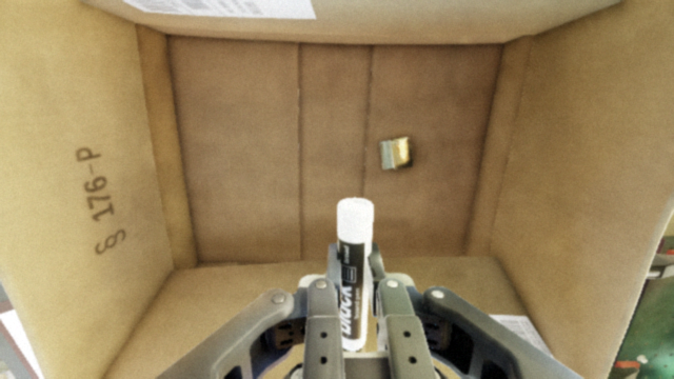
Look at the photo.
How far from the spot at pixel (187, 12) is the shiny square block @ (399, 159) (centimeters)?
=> 29.8
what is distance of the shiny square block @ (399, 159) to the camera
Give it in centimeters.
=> 41.0
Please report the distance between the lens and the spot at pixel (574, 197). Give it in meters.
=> 0.258
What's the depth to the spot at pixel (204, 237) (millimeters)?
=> 459
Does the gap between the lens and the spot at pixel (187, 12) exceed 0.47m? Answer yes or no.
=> No
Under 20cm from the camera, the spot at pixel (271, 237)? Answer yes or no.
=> No
